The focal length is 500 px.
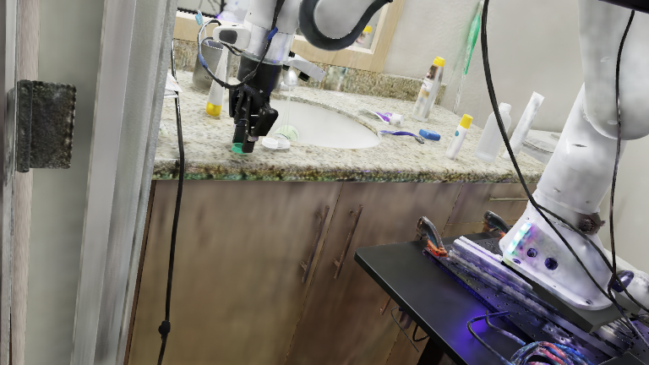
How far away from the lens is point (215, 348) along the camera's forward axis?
3.730ft

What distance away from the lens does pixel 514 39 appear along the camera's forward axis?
74.83 inches

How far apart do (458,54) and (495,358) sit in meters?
1.28

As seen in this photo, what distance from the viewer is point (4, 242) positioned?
0.66 meters

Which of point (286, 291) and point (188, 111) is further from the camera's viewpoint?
point (286, 291)

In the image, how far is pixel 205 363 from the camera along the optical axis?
114.5 centimetres

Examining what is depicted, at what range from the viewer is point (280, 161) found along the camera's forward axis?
94.3 centimetres

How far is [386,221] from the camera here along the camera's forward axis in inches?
47.81

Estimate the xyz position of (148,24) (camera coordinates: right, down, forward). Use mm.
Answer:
(-233, -210, 659)

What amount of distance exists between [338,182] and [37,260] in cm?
57.6

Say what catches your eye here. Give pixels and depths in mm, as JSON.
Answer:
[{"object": "black power cord", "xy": [182, 169], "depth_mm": 820}, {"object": "small bottle", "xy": [458, 134], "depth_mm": 1238}, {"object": "spray bottle", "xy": [424, 101], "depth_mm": 1520}]

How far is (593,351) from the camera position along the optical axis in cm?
84.6

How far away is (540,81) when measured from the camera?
2099 millimetres

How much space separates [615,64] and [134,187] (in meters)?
0.77

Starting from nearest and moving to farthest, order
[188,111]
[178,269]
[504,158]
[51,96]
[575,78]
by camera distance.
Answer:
1. [51,96]
2. [178,269]
3. [188,111]
4. [504,158]
5. [575,78]

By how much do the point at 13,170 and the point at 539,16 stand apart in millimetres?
1869

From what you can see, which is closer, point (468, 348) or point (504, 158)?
point (468, 348)

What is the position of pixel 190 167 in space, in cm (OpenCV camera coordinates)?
(-22.7, -2.5, 84.3)
